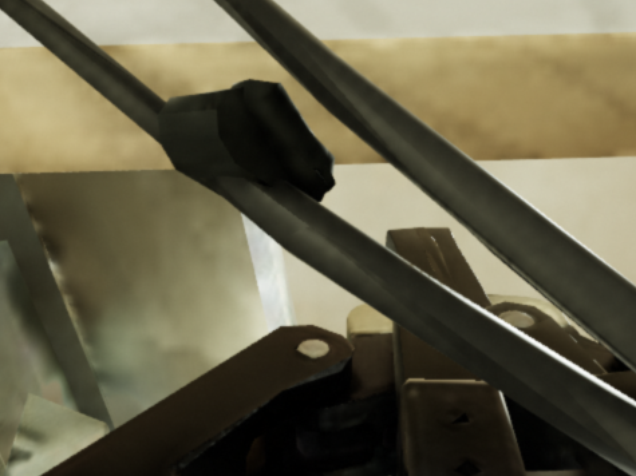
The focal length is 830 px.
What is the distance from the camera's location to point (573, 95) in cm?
11.6

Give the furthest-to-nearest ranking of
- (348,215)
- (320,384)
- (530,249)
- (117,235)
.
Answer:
(348,215), (117,235), (320,384), (530,249)

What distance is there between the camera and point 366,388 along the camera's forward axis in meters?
0.120

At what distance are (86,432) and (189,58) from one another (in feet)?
1.595

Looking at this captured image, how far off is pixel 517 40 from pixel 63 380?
1.936 ft

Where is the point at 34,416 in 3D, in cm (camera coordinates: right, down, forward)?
(-19.5, 12.3, 56.4)

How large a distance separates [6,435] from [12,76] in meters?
0.542

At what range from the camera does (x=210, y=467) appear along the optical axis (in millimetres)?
100

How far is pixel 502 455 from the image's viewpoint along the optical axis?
9.0 centimetres

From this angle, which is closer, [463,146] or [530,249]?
[530,249]

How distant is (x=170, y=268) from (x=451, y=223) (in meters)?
0.912

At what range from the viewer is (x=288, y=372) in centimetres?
11.3

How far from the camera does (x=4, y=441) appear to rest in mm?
588

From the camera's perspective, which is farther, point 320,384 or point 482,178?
point 320,384

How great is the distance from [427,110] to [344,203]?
118.5cm

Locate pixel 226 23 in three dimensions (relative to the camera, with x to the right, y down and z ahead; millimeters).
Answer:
(-12, -29, 112)

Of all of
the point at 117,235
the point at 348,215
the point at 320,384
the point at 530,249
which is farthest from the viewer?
the point at 348,215

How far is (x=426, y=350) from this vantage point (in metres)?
0.117

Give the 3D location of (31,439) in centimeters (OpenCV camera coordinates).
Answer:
(-19.1, 13.5, 54.9)

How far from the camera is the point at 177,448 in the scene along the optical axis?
0.097 meters

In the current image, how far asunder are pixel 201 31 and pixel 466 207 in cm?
7.2

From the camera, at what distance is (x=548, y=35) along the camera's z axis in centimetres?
11.1
